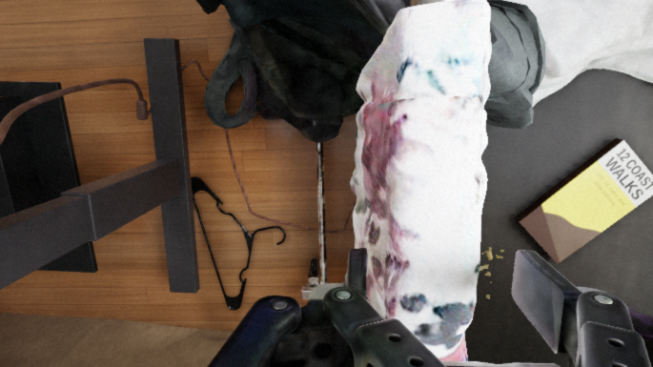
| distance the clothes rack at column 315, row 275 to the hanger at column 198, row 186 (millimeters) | 401 |
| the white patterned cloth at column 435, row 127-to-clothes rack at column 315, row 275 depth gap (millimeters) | 894 |
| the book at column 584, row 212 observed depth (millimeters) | 545 |
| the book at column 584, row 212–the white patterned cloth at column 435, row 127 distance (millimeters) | 518 |
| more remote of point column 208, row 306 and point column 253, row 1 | point column 208, row 306 |
